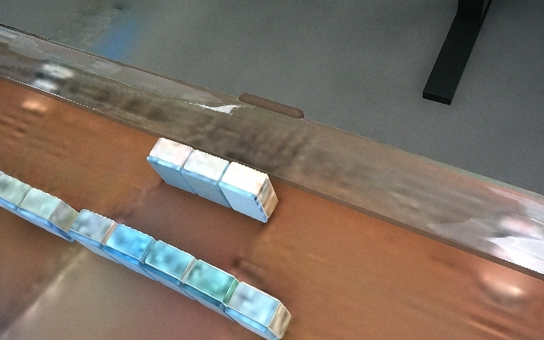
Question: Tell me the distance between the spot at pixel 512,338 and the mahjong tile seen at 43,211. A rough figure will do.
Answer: about 0.36 m

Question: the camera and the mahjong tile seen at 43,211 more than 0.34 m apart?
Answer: yes

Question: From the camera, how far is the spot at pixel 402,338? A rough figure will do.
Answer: about 0.39 m

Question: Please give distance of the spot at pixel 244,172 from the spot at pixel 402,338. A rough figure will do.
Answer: about 0.16 m

